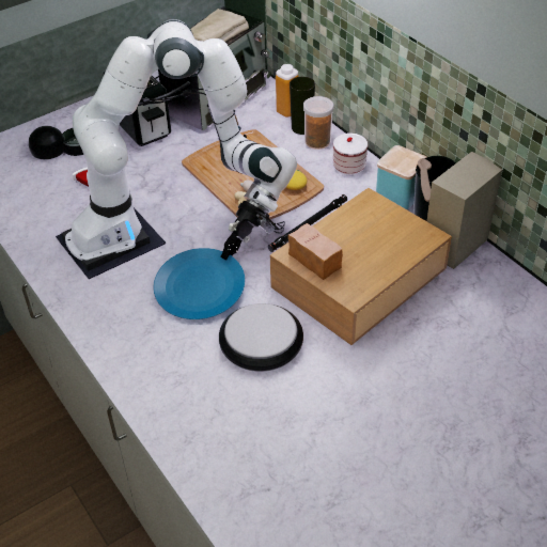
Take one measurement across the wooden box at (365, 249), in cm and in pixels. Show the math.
Actual size ≈ 42.9 cm
Endpoints: (297, 305), (412, 212)
Size in pixels = √((412 - 297)² + (305 - 212)²) = 148 px
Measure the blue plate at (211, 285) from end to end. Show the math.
Actual size ≈ 25.6 cm
Endpoints: (153, 283), (244, 283)
Size in pixels = 244 - 153 = 91 px
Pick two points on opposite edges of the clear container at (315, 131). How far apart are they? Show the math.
Actual size ≈ 8.6 cm
Endpoints: (304, 131), (330, 131)
Size in pixels = 330 - 304 = 26 px
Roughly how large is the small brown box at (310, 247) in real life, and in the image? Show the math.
Actual size ≈ 16.2 cm
Endpoints: (290, 233), (340, 269)
Size in pixels = √((340 - 290)² + (269 - 233)²) = 62 px
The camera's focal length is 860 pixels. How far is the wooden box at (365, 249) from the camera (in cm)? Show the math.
Depth = focal length × actual size / size in pixels = 860 × 42.9 / 148 = 249.3 cm
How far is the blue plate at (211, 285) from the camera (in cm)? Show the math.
Depth = focal length × actual size / size in pixels = 860 × 25.6 / 91 = 241.9 cm
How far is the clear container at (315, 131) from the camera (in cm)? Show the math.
Depth = focal length × actual size / size in pixels = 860 × 8.6 / 26 = 284.5 cm
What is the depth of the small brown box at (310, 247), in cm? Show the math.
Depth = focal length × actual size / size in pixels = 860 × 16.2 / 62 = 224.7 cm
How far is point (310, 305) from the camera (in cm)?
232.1
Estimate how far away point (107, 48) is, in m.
3.062
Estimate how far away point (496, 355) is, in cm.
224.3
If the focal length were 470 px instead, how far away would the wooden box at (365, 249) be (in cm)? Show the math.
Depth = focal length × actual size / size in pixels = 470 × 42.9 / 148 = 136.2 cm
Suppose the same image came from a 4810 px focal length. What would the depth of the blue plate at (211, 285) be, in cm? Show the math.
Depth = focal length × actual size / size in pixels = 4810 × 25.6 / 91 = 1353.1 cm
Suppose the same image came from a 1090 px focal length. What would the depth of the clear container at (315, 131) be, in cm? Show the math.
Depth = focal length × actual size / size in pixels = 1090 × 8.6 / 26 = 360.5 cm
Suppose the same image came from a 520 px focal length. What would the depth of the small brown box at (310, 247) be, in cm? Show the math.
Depth = focal length × actual size / size in pixels = 520 × 16.2 / 62 = 135.9 cm
